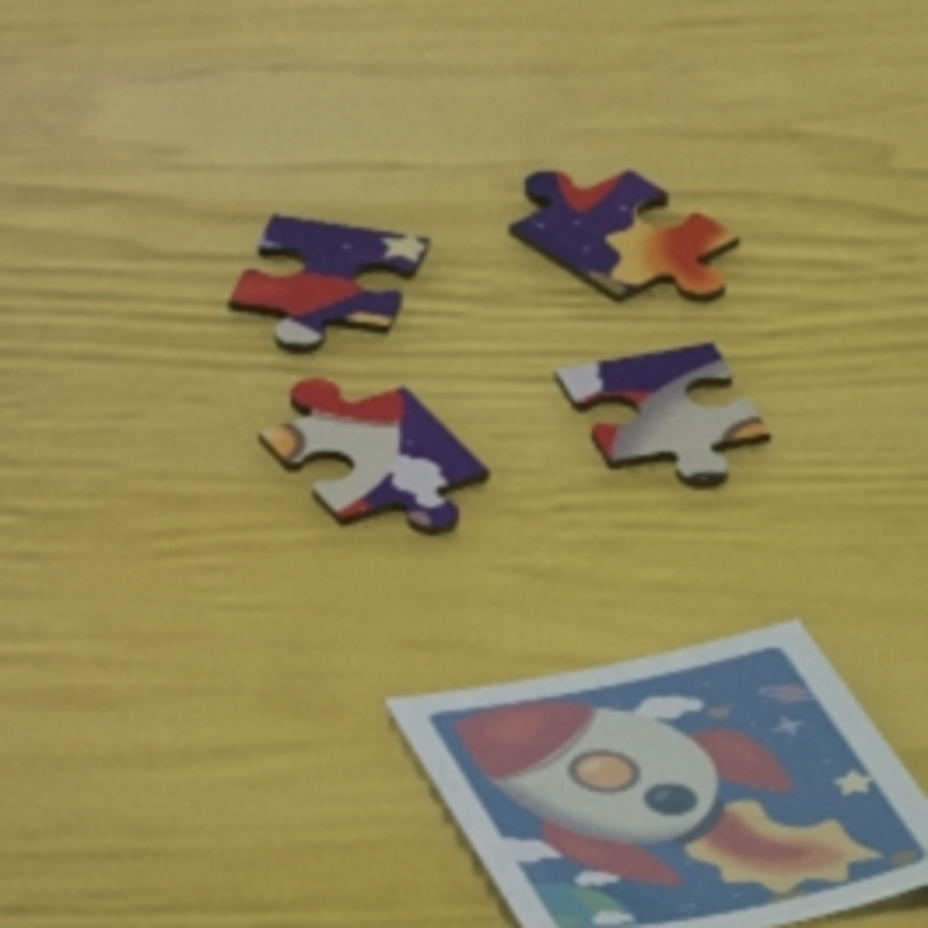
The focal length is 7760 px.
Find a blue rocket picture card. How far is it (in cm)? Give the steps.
Pixel: (569, 838)
Opposite edges: (466, 835), (895, 753)
Apparent span = √((895 - 466)² + (835 - 753)²) = 437 px
Real span ≈ 7.5 cm
Depth = focal length · real span / apparent span = 7760 · 7.5 / 437 = 133.2 cm
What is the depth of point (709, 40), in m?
1.499
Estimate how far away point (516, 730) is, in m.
1.318
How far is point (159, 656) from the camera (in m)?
1.340
